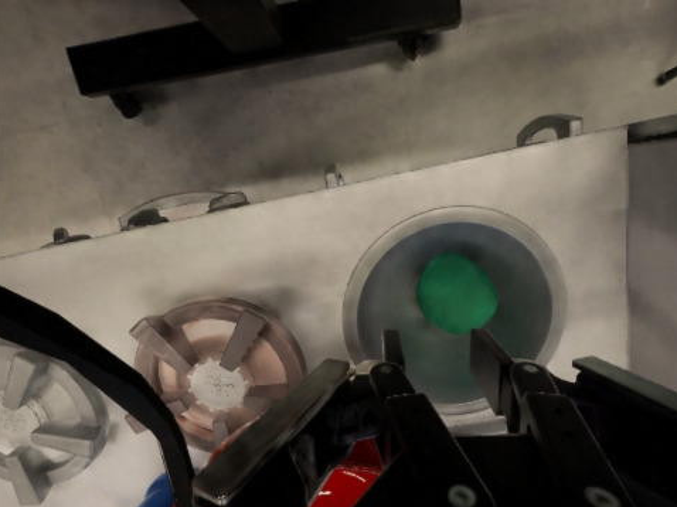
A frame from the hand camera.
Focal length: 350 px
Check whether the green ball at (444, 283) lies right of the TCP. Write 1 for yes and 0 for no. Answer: 1
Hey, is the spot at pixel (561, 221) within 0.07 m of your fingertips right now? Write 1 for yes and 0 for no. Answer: 0
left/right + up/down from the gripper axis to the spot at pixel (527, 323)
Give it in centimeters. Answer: Right 9.8 cm, down 3.1 cm
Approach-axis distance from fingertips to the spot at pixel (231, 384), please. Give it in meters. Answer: Approximately 0.077 m
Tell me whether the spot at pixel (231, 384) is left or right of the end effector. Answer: Left
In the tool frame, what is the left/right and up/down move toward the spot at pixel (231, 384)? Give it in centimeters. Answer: Left 13.2 cm, down 6.8 cm
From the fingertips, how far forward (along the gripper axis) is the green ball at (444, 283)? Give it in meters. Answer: Approximately 0.099 m
